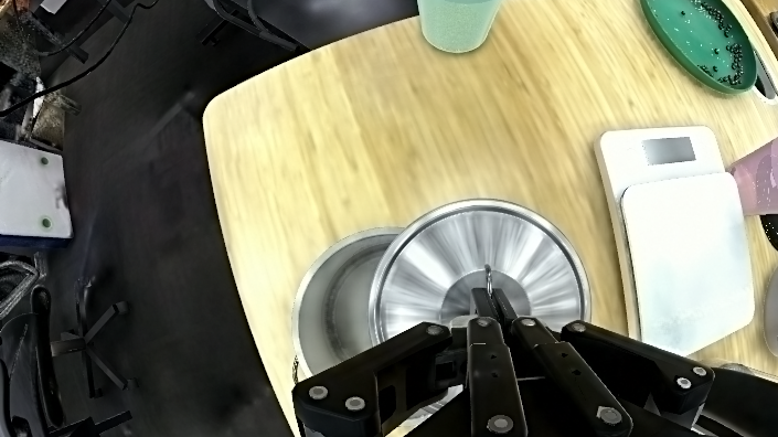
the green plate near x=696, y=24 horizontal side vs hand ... right
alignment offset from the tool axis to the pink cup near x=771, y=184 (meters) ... right: 0.27; up: 0.07
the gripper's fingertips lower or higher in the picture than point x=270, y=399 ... higher
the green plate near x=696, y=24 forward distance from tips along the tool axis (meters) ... 0.18
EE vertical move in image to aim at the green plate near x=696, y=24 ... up
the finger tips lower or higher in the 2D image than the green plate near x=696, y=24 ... lower
